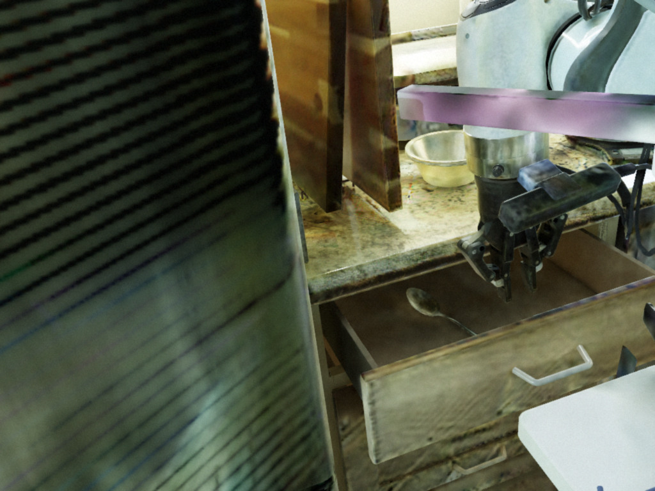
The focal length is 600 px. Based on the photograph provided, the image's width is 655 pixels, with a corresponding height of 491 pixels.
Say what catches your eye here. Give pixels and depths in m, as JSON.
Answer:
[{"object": "silver bowl", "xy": [424, 145], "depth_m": 0.992}, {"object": "silver spoon", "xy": [430, 307], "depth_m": 0.954}]

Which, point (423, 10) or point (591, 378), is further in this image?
point (423, 10)

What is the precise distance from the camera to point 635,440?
0.55 meters

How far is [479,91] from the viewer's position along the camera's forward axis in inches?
14.73

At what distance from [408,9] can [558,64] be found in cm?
83.3

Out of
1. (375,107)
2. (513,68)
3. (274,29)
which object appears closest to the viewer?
(513,68)

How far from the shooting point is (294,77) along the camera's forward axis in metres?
0.88

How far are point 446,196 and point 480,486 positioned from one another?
21.93 inches

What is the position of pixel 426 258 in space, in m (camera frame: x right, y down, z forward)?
(0.131, 0.017, 0.784)

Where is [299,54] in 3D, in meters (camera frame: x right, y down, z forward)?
(-0.041, -0.273, 0.853)

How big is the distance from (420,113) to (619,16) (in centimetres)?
20.7

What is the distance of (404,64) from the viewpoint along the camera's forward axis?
107.4 centimetres

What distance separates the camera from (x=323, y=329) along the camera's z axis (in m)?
0.93

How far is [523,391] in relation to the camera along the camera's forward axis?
2.507 feet

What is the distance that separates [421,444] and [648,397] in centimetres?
26.8

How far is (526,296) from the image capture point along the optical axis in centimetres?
95.7

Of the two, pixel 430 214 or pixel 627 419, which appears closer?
pixel 627 419

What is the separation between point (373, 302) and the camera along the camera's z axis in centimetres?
99.0
